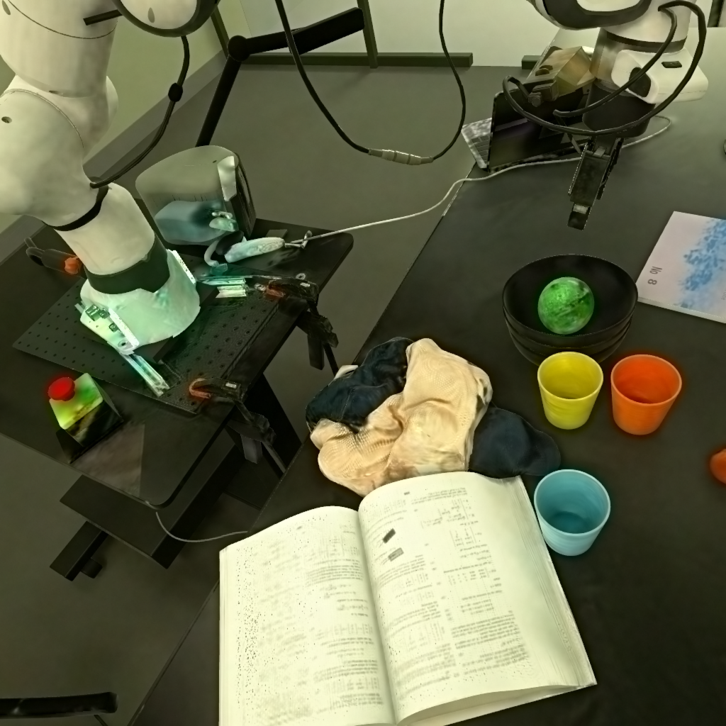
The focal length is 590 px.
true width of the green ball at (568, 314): 0.07 metres
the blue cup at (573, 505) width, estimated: 0.08 metres
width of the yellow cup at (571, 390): 0.07 metres
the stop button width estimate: 0.09 metres
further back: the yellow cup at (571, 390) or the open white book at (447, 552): the yellow cup
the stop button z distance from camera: 0.88 metres
